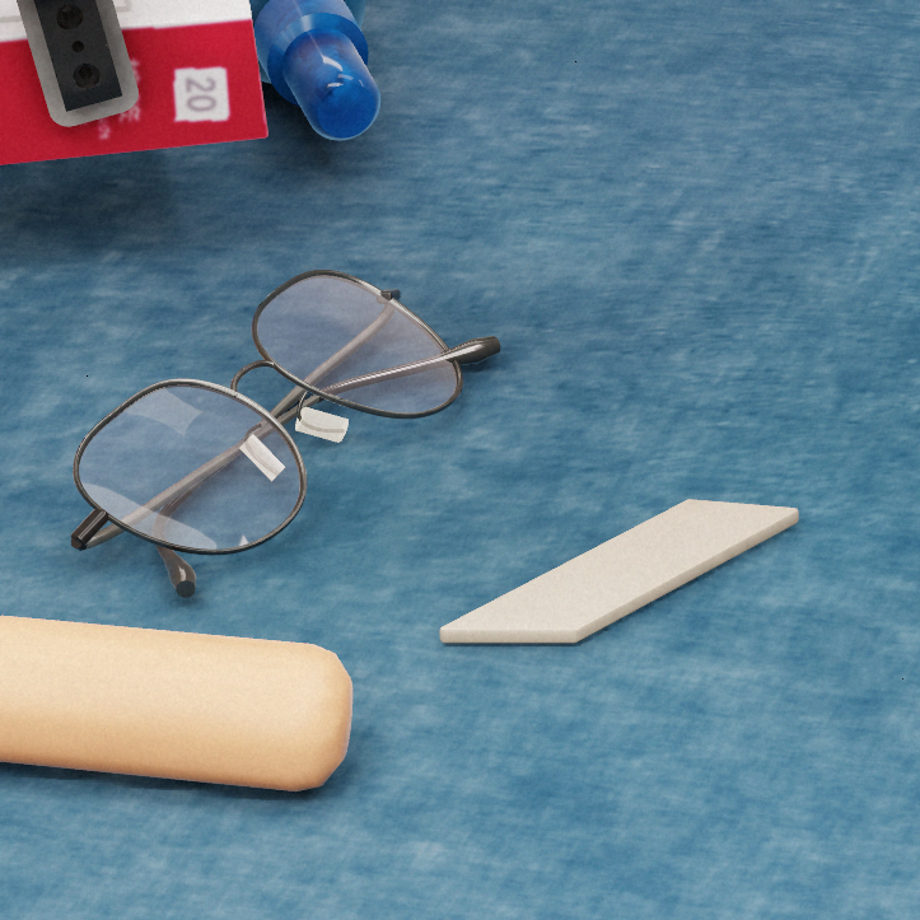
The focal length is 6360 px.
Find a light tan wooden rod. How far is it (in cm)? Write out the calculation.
Location: (69, 681)
Opposite edges: (165, 778), (179, 632)
Size in pixels = sqrt((179 - 165)**2 + (778 - 632)**2) = 147 px
Real size ~ 3.1 cm
Depth = focal length * real size / size in pixels = 6360 * 3.1 / 147 = 134.1 cm
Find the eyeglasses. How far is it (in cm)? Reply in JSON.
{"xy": [224, 456], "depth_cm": 145.0}
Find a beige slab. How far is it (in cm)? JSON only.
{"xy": [694, 550], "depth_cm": 143.4}
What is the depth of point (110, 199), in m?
1.606
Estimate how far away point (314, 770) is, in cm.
134.0
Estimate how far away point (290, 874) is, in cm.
132.3
